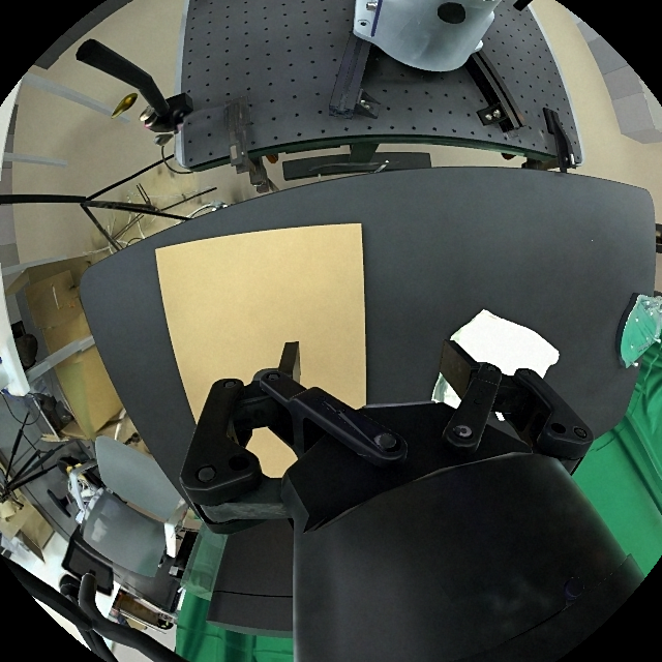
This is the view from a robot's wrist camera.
The real-world distance between the point at (x=519, y=341) and the point at (x=566, y=462) is approximately 37.3 centimetres.
Measured from the camera, the point at (x=413, y=383) sits behind the point at (x=371, y=260) by 6.1 centimetres.
Relative to the camera, the point at (x=519, y=341) sits at a depth of 36.9 centimetres.
Measured point to point, the point at (x=515, y=92) and the point at (x=413, y=383) are 51.6 centimetres apart.
The depth of the point at (x=566, y=462) is 6.6 centimetres.
The camera sees the point at (x=558, y=452) at a depth of 6.7 centimetres.
Relative to the camera, the point at (x=324, y=330) sits at a depth of 37.8 centimetres.
